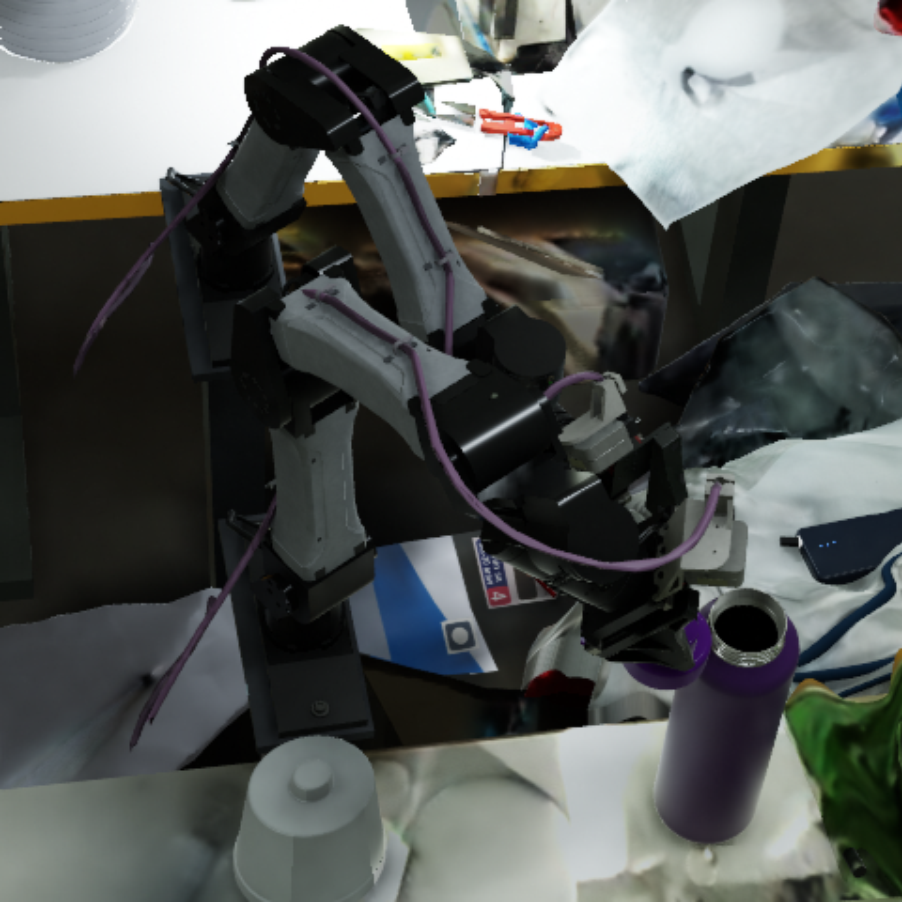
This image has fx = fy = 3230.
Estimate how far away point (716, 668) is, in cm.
247.9
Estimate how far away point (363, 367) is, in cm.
226.7
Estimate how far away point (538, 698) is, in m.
3.033
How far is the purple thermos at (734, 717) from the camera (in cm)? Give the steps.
Actual span ≈ 8.7 cm
Opposite edges: (672, 700), (777, 730)
Apparent span = √((777 - 672)² + (730 - 700)²) = 109 px
Depth = focal length × actual span / apparent span = 3230 × 8.7 / 109 = 257.8 cm
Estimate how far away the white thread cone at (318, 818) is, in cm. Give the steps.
Actual span ≈ 11.2 cm
Opposite edges: (242, 818), (381, 818)
Apparent span = 381 - 242 = 139 px
Depth = focal length × actual span / apparent span = 3230 × 11.2 / 139 = 260.3 cm
